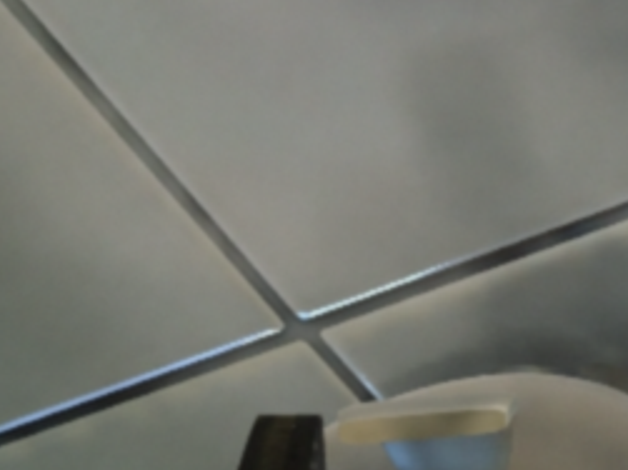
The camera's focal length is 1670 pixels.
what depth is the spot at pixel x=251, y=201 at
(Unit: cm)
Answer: 28.7 centimeters or so.
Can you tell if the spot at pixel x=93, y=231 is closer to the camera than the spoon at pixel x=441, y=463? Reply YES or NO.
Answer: NO
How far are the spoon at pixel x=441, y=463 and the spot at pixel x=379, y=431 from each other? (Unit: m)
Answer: About 0.041 meters, straight-line.
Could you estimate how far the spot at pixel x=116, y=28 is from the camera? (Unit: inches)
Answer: I'd estimate 10.6 inches.
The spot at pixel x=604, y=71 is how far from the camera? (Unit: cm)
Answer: 25.1 centimeters from the camera.
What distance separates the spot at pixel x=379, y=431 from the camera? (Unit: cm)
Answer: Maybe 13.2 centimeters.
